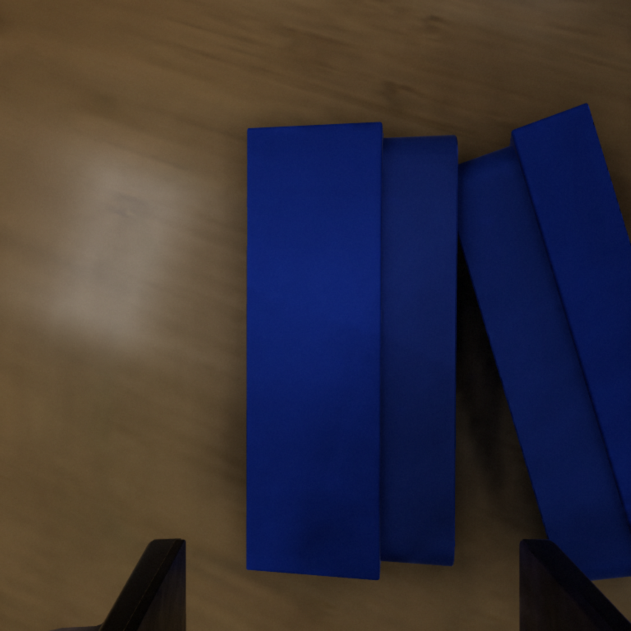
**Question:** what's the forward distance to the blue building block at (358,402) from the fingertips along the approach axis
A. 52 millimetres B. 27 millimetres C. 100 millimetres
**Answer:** B

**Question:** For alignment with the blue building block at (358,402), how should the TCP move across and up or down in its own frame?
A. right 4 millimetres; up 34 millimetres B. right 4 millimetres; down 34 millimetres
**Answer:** A

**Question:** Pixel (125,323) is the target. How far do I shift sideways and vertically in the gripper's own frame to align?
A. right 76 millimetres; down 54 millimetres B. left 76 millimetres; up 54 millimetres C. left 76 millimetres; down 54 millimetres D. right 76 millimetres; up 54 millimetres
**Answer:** B

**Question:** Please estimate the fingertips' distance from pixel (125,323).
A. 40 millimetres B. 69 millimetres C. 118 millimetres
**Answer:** C

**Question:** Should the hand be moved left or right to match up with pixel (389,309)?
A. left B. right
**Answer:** B

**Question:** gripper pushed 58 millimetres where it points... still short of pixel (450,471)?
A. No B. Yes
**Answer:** A

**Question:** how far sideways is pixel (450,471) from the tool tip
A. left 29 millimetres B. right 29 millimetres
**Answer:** B

